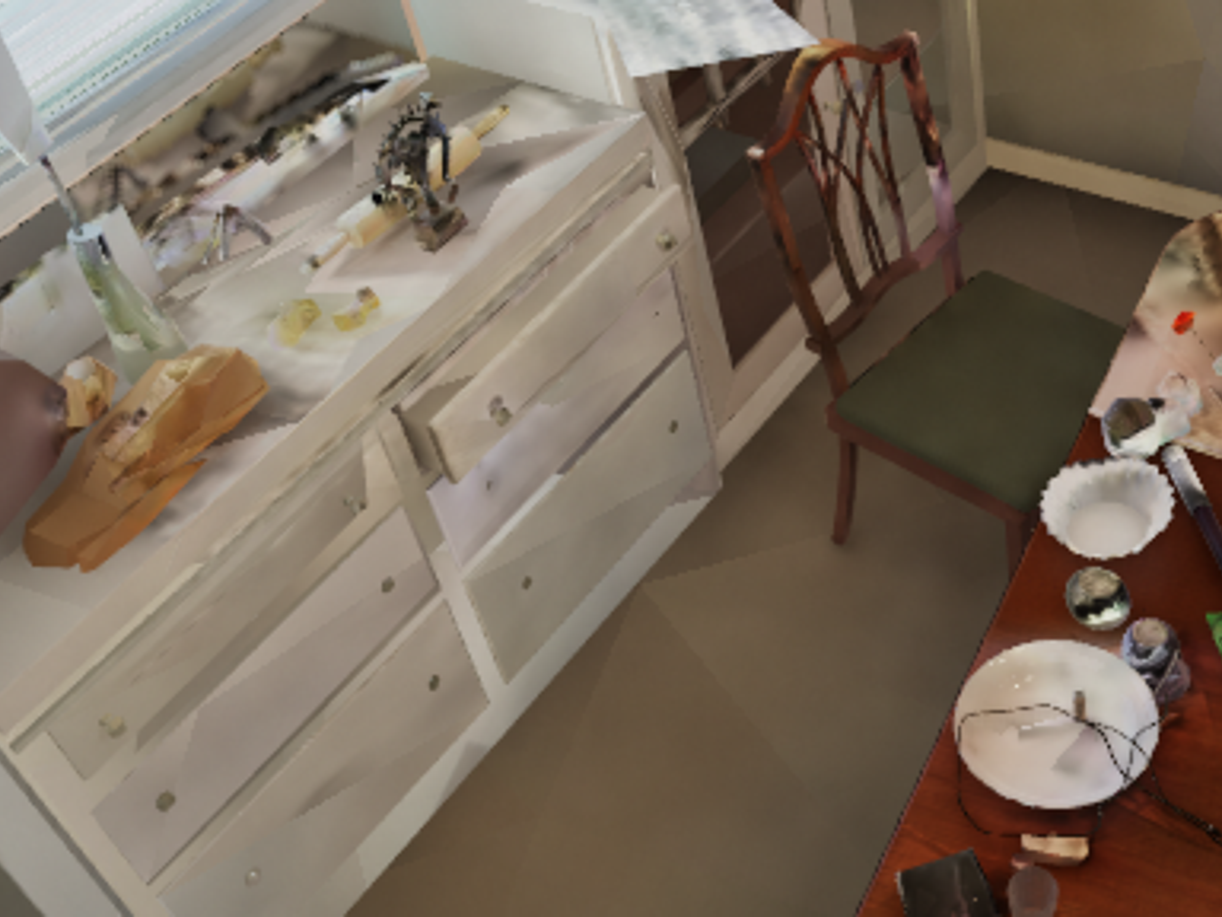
Prompt: In this image, is the white fluted container narrower than 0.3 m?
1) Yes
2) No
Response: 1

Prompt: From where this photo was taken, how far away is the white fluted container?
1) 0.73 m
2) 1.04 m
3) 1.49 m
4) 2.12 m
Response: 4

Prompt: What's the actual width across the white plate?
1) 0.12 m
2) 0.22 m
Response: 2

Prompt: If I'm looking through this camera, how far away is the side chair?
1) 5.10 m
2) 2.82 m
Response: 2

